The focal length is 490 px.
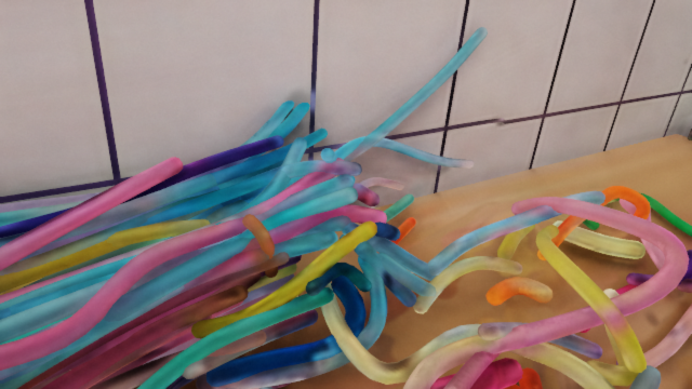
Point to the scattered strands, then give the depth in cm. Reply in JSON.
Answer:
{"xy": [546, 243], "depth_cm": 19.7}

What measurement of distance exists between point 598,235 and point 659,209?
0.089 metres

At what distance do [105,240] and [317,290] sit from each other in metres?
0.074

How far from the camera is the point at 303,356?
0.572 feet

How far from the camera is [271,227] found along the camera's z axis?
7.17 inches

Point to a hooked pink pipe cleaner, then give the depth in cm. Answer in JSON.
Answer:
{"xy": [652, 231], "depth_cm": 18.0}

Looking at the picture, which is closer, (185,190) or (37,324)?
(37,324)

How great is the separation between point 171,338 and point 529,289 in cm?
14.1

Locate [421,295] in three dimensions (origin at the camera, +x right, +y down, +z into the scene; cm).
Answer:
(3.1, 4.1, 20.2)

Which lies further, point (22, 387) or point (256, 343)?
point (256, 343)

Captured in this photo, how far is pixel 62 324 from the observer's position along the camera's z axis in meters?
0.133

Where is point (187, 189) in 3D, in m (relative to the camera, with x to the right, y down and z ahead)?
(-0.063, -0.002, 0.197)

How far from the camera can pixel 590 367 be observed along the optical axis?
6.19 inches

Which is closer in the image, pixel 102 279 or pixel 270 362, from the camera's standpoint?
pixel 102 279

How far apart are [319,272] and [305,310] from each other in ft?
0.049

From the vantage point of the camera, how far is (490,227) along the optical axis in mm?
226

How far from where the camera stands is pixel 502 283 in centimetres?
20.7

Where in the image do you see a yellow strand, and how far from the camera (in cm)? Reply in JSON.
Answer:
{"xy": [197, 330], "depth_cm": 17.6}

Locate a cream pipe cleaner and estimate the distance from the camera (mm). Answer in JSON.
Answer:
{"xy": [340, 331], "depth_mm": 174}

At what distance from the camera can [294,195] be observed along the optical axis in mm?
187

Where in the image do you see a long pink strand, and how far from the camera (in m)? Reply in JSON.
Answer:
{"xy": [125, 276], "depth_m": 0.147}

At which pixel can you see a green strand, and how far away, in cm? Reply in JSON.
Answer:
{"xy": [682, 225], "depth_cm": 31.7}

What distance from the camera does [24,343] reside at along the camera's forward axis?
0.129 metres
